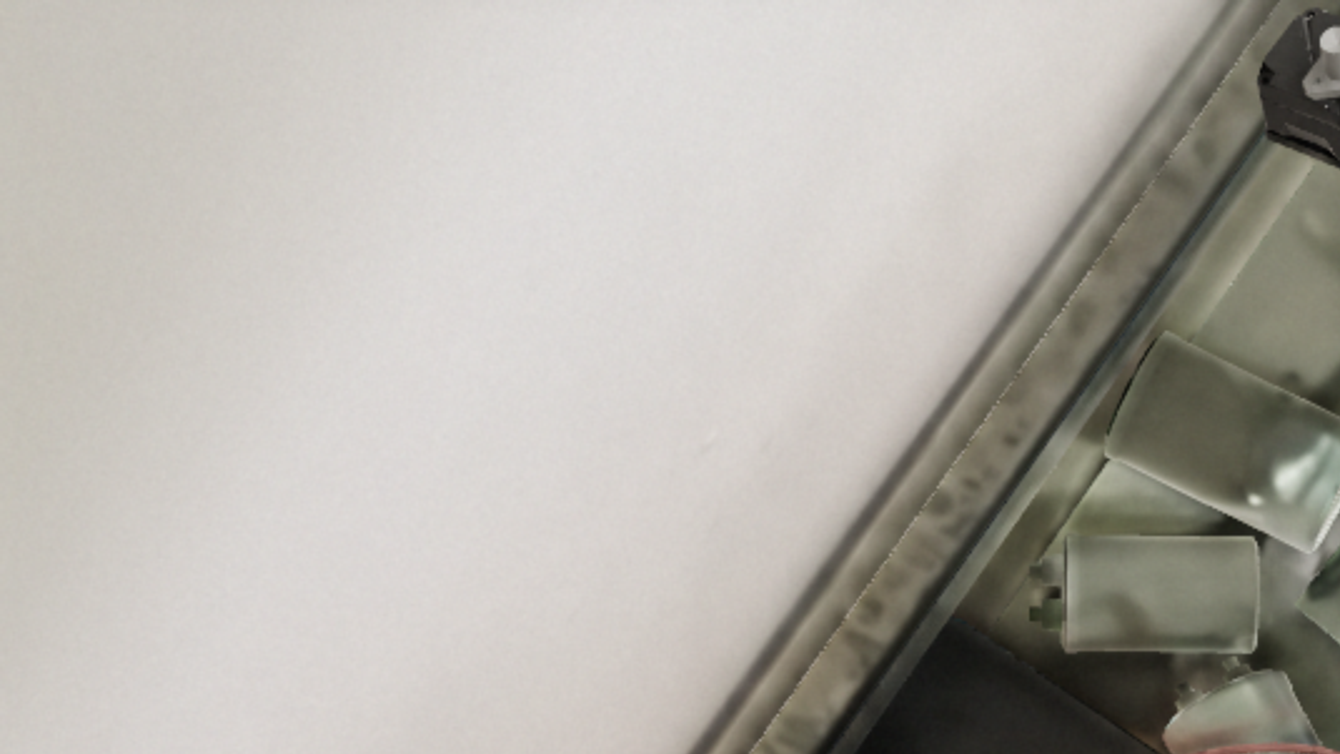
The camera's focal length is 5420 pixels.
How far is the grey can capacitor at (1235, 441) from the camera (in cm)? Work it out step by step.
Real size ≈ 3.7 cm
Opposite edges: (1205, 503), (1266, 380)
Apparent size = √((1266 - 1205)² + (503 - 380)²) = 137 px
Distance = focal length · real size / apparent size = 5420 · 3.7 / 137 = 146.4 cm
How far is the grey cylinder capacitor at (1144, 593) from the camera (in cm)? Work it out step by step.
Real size ≈ 5.3 cm
Opposite edges: (1062, 592), (1259, 595)
Apparent size = √((1259 - 1062)² + (595 - 592)²) = 197 px
Distance = focal length · real size / apparent size = 5420 · 5.3 / 197 = 145.8 cm
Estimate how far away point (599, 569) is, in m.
1.237
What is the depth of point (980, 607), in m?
1.513
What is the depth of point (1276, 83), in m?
1.252
